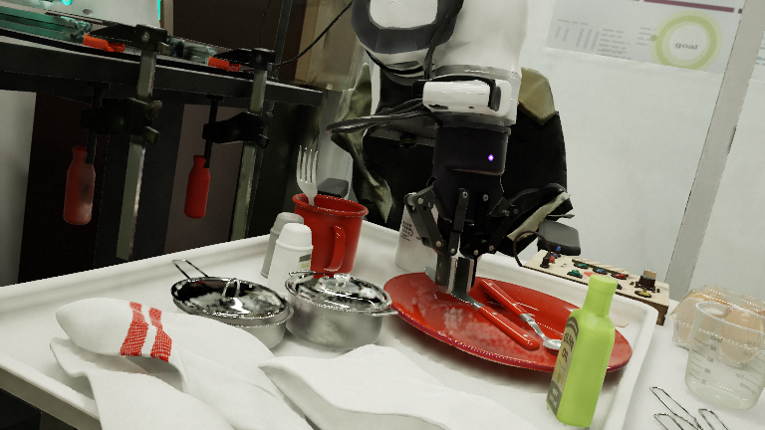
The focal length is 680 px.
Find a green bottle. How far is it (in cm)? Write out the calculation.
Position in the image: (575, 374)
Endpoints: (565, 423), (605, 275)
Apparent size = sqrt((605 - 565)**2 + (423 - 275)**2) = 153 px
True size ~ 11.9 cm
Distance from the camera = focal length * true size / apparent size = 680 * 11.9 / 153 = 52.9 cm
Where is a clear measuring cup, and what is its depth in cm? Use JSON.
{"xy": [740, 335], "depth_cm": 61.3}
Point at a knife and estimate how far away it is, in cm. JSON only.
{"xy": [526, 340], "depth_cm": 58.7}
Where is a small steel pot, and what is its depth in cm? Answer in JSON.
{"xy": [358, 327], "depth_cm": 58.1}
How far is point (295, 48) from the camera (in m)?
1.879
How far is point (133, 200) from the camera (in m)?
0.743
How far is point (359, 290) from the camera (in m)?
0.608
